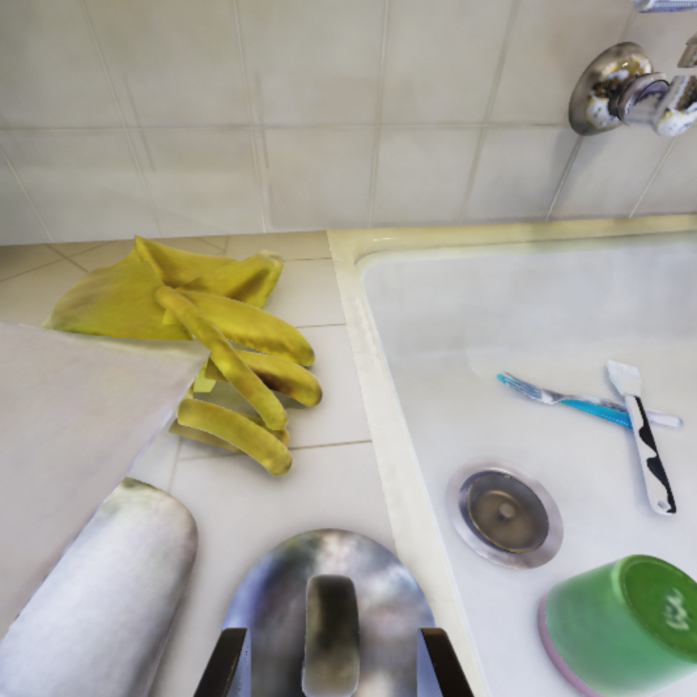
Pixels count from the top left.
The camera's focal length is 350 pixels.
The green cup at (617,647) has a depth from the camera of 21cm.
The pastry brush at (654,485) has a depth from the camera of 36cm.
The sink drain strainer at (497,514) has a depth from the camera of 37cm.
The spot at pixel (590,183) has a depth from the camera of 43cm.
